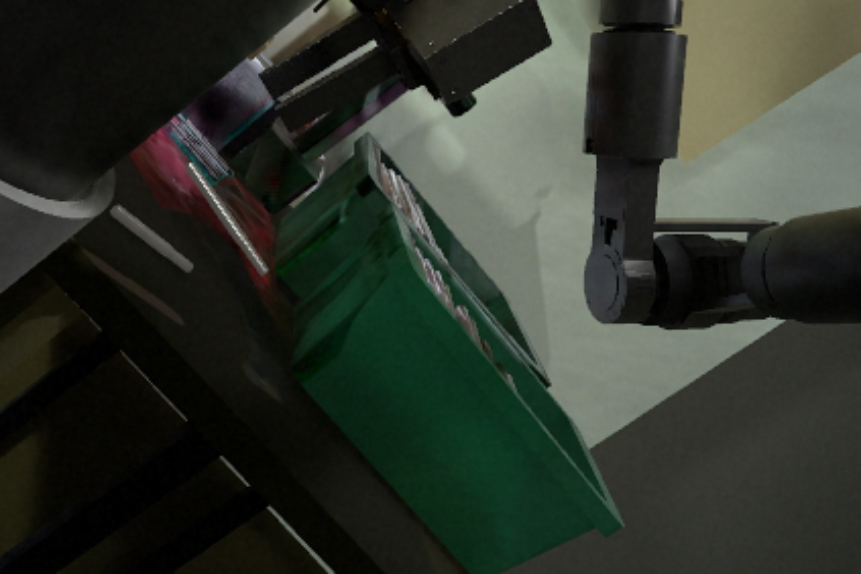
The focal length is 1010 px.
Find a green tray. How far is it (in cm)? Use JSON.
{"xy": [444, 426], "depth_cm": 84.0}
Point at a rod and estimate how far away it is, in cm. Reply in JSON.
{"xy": [149, 239], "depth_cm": 75.6}
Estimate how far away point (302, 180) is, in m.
1.087
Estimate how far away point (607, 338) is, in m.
1.284
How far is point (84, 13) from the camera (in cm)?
28.9
